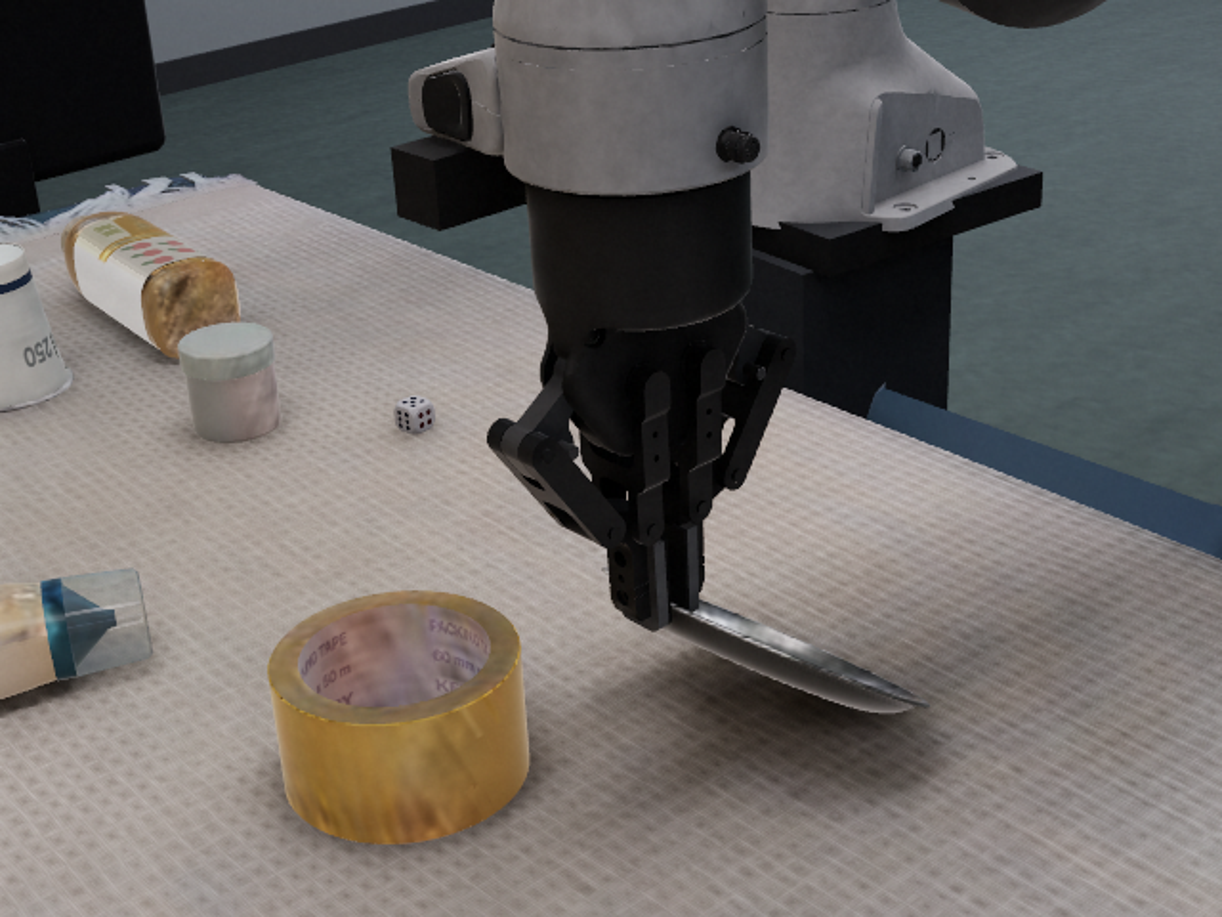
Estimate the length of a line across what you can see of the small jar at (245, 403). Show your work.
Actual size ~ 4.8 cm
Endpoints: (191, 412), (278, 398)
Apparent size = sqrt((278 - 191)**2 + (412 - 398)**2) = 88 px
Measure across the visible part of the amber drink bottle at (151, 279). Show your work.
Actual size ~ 6.2 cm
Endpoints: (122, 323), (179, 240)
Apparent size = sqrt((179 - 122)**2 + (323 - 240)**2) = 101 px
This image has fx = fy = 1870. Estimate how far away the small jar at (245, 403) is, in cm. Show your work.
Depth = focal length * actual size / apparent size = 1870 * 4.8 / 88 = 102.0 cm
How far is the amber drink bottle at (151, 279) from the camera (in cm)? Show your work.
Depth = focal length * actual size / apparent size = 1870 * 6.2 / 101 = 114.8 cm
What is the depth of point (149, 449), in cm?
102.7
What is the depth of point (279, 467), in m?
0.999
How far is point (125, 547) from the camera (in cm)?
92.6
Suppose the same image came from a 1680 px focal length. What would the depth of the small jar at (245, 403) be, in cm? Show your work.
Depth = focal length * actual size / apparent size = 1680 * 4.8 / 88 = 91.6 cm
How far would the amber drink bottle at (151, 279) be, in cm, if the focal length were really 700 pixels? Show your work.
Depth = focal length * actual size / apparent size = 700 * 6.2 / 101 = 43.0 cm
